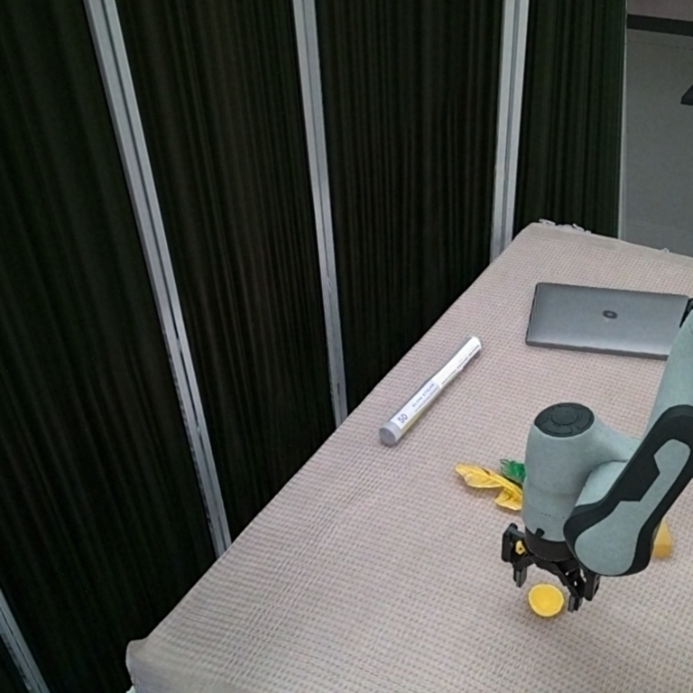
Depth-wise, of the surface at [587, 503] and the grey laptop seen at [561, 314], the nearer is the surface at [587, 503].
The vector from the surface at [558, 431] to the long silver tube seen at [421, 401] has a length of 0.59 m.
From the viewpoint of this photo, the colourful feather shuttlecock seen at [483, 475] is 1.51 m away.
